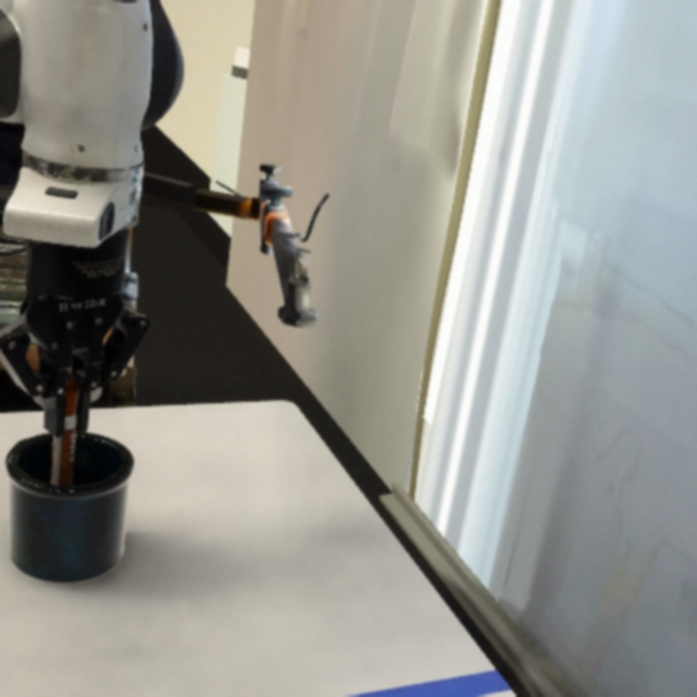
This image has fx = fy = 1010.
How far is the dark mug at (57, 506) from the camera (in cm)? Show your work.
Physical size ≈ 9.4 cm
Edge pixels: (10, 506), (127, 506)
Size in the image = 127 - 10 = 117 px
Distance from the camera = focal length × physical size / size in the image = 1010 × 9.4 / 117 = 81.1 cm
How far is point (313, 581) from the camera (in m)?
0.90
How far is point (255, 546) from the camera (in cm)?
93.6
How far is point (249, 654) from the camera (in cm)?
79.5
